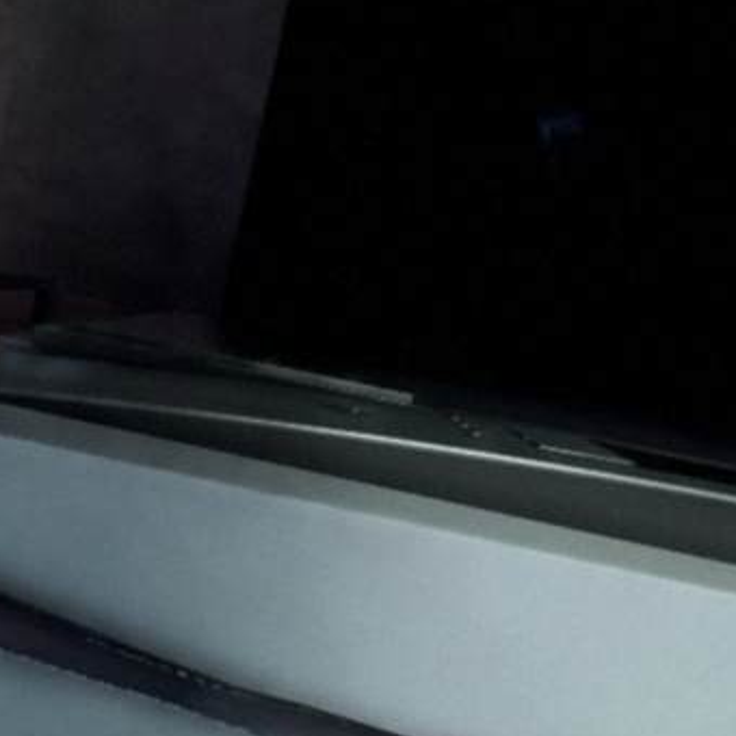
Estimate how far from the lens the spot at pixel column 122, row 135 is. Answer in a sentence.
The spot at pixel column 122, row 135 is at a depth of 104.4 cm.

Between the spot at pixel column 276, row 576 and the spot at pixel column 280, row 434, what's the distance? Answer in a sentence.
The spot at pixel column 276, row 576 and the spot at pixel column 280, row 434 are 5.5 cm apart.

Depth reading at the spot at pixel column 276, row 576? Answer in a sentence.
The spot at pixel column 276, row 576 appears at a camera distance of 21.8 cm.

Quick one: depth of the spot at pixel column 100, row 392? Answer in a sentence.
The distance between the camera and the spot at pixel column 100, row 392 comes out to 26.8 cm.

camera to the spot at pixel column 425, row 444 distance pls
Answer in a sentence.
Seen from the camera, the spot at pixel column 425, row 444 lies at a depth of 26.6 cm.

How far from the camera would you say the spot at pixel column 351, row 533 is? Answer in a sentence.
Along the camera's viewing axis, the spot at pixel column 351, row 533 is 21.9 cm out.

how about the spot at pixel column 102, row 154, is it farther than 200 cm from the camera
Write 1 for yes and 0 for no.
0

